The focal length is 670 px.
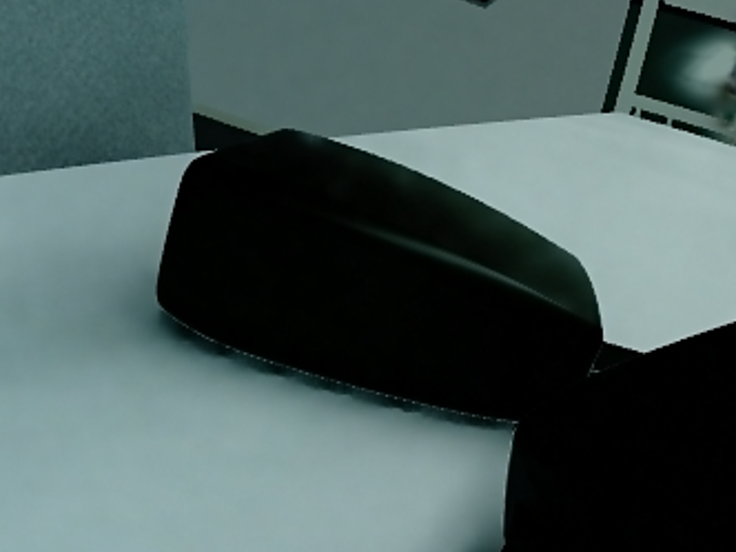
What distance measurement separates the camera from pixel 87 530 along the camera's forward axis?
0.07 metres

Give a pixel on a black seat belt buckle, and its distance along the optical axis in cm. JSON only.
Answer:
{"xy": [473, 322], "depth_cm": 10.2}

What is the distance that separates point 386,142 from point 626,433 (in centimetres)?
29.8

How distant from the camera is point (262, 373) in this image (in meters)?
0.11

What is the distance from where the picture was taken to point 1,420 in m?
0.08

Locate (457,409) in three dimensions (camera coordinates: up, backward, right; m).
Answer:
(-0.022, -0.108, 0.014)

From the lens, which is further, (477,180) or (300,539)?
(477,180)

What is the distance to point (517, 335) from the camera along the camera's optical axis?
0.10m

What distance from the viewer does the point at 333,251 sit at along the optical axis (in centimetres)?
10.2

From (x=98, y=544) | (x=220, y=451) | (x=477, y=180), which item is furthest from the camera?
(x=477, y=180)

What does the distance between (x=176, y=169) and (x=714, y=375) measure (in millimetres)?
183

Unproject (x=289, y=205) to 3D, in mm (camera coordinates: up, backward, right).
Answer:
(11, -102, -12)

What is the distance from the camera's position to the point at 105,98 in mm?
226

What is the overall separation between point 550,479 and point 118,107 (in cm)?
21.6

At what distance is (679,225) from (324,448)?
0.899 ft

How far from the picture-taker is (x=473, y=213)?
0.12m

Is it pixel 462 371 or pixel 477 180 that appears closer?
pixel 462 371

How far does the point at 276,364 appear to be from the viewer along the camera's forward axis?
0.12 metres
